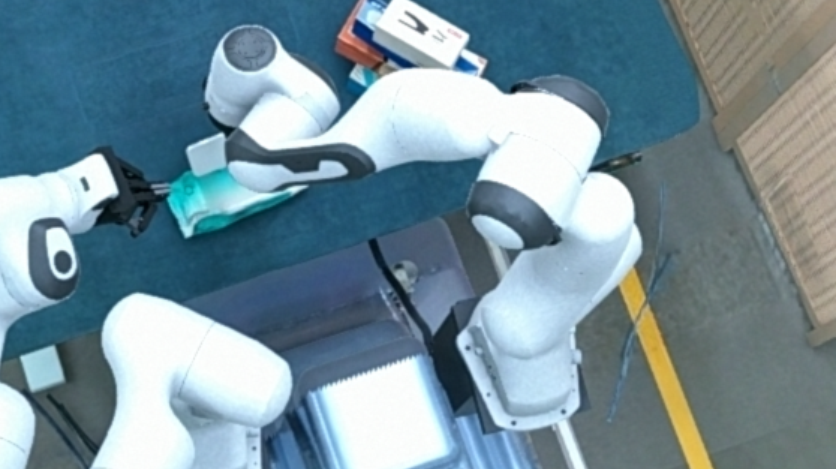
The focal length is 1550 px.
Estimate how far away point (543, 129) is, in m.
1.773
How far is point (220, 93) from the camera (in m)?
2.063
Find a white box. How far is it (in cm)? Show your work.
Pixel: (435, 50)
Endpoints: (382, 15), (457, 58)
Span in pixels = √((457 − 382)² + (58 − 15)²) = 86 px
Actual span ≈ 13.1 cm
Distance = focal length × actual span / span in pixels = 1550 × 13.1 / 86 = 236.1 cm
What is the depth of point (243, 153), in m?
1.992
